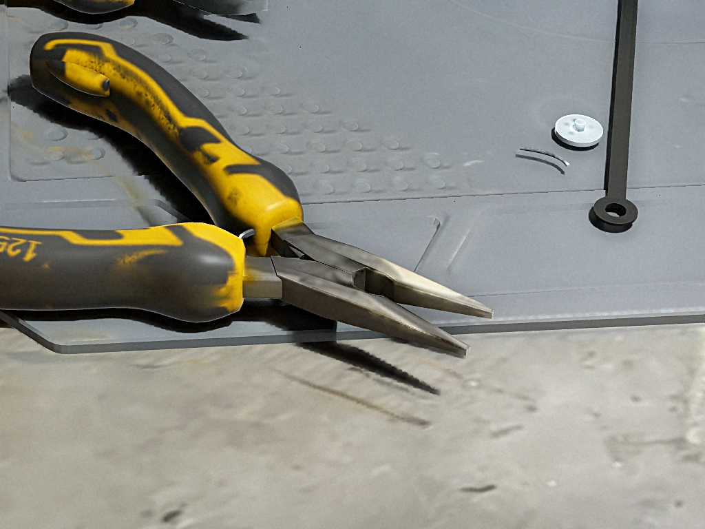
The yellow black long nose pliers located at column 200, row 257 and the small white disc located at column 583, row 136 are 4.4 inches apart.
Pixel column 504, row 260 and pixel column 603, row 437 are 2.1 inches apart.
Pixel column 456, row 180 and pixel column 538, row 58 are 2.2 inches apart.
Pixel column 122, row 399 and pixel column 442, row 176 are 3.9 inches apart.
In this image, the depth of the yellow black long nose pliers located at column 200, row 257 is roughly 13.4 inches.
Comparing the small white disc located at column 583, row 136 and pixel column 603, row 437, the smaller distance from the camera belongs to pixel column 603, row 437.
From the viewpoint of this photo, pixel column 409, row 528 is 12.5 inches away.
